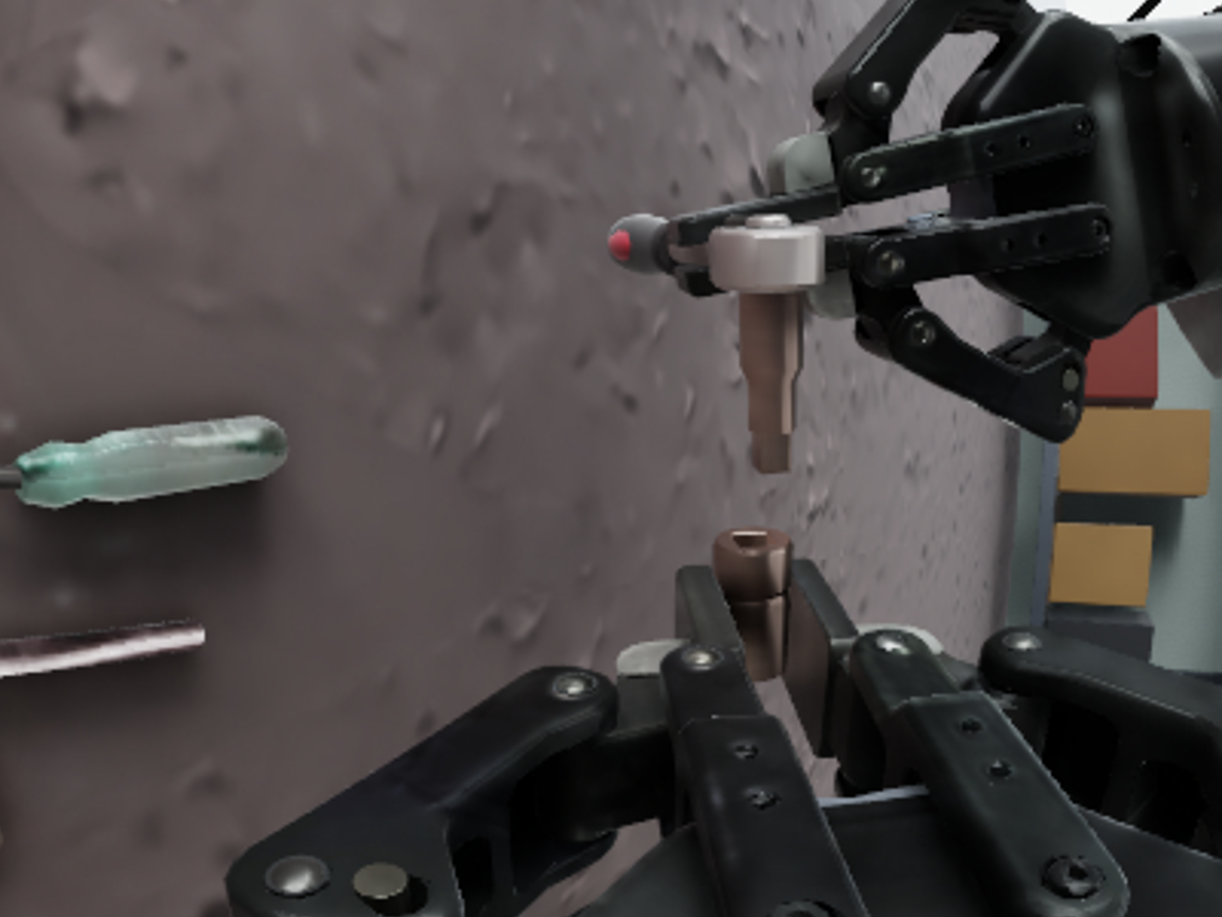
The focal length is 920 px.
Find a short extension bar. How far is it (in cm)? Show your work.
Pixel: (771, 383)
Endpoints: (771, 294), (771, 473)
Apparent span = 473 - 294 = 179 px
Real span ≈ 3.4 cm
Depth = focal length × real span / apparent span = 920 × 3.4 / 179 = 17.5 cm
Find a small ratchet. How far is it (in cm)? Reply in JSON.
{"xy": [746, 243], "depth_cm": 15.5}
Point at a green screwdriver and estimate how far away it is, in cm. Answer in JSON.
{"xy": [74, 472], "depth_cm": 18.1}
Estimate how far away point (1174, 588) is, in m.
1.586
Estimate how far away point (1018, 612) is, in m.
1.779
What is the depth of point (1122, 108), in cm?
19.2
